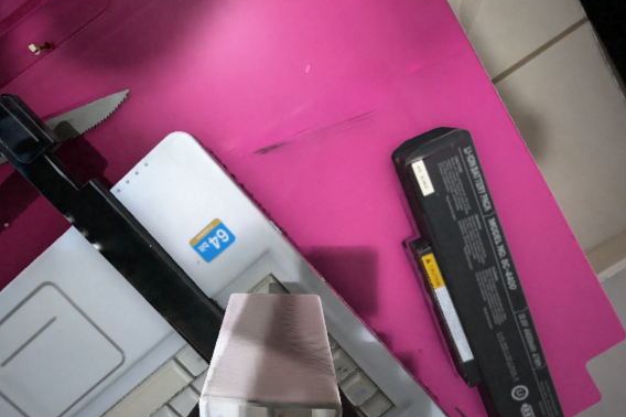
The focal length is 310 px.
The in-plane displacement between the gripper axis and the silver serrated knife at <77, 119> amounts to 12.2 centimeters to the left and 8.3 centimeters up.
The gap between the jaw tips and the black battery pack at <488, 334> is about 16.6 centimeters.
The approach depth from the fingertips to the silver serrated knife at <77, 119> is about 10.9 centimeters.
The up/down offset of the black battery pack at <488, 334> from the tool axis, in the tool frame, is 5.0 centimeters down.
